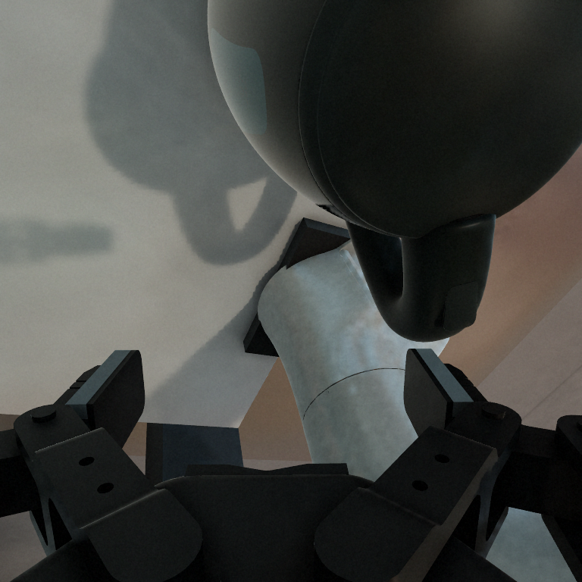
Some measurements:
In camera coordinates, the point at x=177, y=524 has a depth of 0.061 m.
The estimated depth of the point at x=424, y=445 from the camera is 0.083 m.
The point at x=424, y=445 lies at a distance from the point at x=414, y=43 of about 0.108 m.
